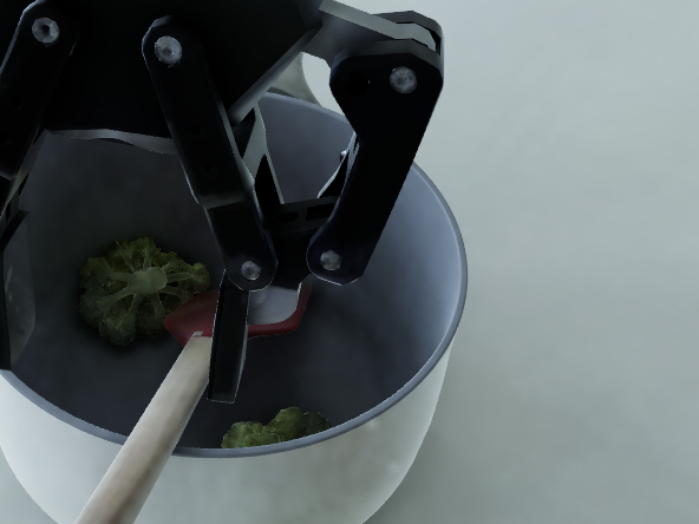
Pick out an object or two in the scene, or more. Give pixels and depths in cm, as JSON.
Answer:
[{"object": "broccoli", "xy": [124, 275], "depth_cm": 54.4}]

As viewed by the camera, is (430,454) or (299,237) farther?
(430,454)

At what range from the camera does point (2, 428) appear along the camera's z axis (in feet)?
1.423

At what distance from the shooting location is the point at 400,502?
0.518 m

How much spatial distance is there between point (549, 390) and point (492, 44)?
287mm

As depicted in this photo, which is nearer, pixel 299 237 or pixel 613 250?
pixel 299 237

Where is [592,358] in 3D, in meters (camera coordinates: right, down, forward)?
(0.125, 0.050, 0.589)

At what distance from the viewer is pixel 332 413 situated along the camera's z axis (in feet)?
1.737

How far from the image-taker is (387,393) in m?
0.537

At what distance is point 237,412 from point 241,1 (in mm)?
316

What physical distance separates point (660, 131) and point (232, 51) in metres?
0.530

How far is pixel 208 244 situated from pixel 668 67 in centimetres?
36.3

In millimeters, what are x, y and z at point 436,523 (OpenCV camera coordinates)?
(39, 118, 512)

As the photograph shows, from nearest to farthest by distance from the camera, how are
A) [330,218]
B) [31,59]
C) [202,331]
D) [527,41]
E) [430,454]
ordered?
1. [31,59]
2. [330,218]
3. [202,331]
4. [430,454]
5. [527,41]

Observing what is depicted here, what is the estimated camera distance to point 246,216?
0.258 meters

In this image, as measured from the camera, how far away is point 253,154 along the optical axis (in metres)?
0.263

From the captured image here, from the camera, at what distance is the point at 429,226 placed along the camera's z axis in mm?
493

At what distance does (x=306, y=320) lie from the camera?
1.859 ft
